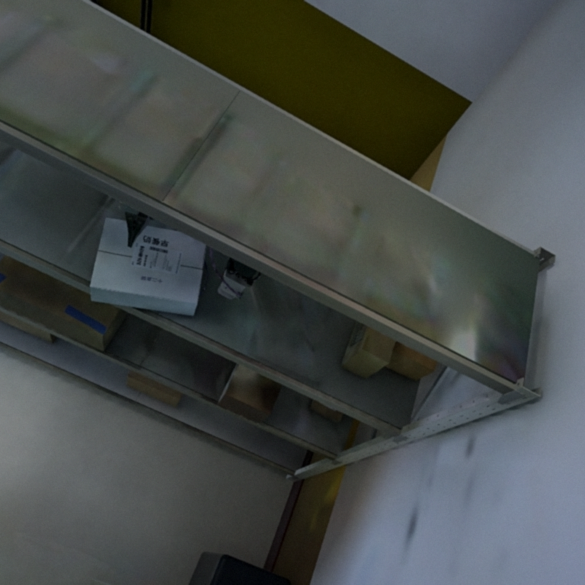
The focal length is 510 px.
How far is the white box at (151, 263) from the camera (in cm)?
140.7
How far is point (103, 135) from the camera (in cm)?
99.5
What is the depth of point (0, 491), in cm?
215.7
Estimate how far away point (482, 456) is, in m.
1.207
